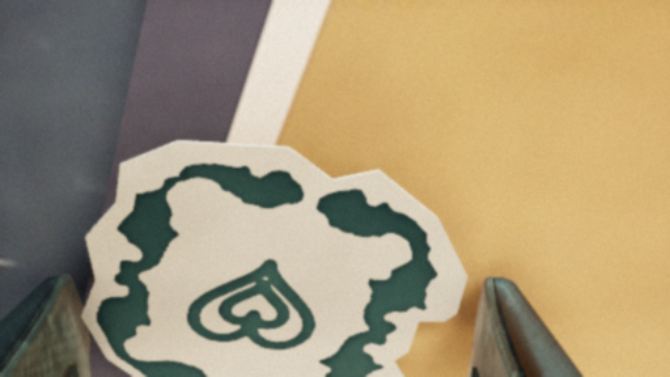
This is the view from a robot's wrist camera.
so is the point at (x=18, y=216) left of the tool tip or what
yes
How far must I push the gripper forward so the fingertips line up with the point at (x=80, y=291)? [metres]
0.005m.
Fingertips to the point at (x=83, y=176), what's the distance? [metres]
About 0.033m straight-line.
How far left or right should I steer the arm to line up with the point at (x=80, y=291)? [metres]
It's 0.029m to the left.
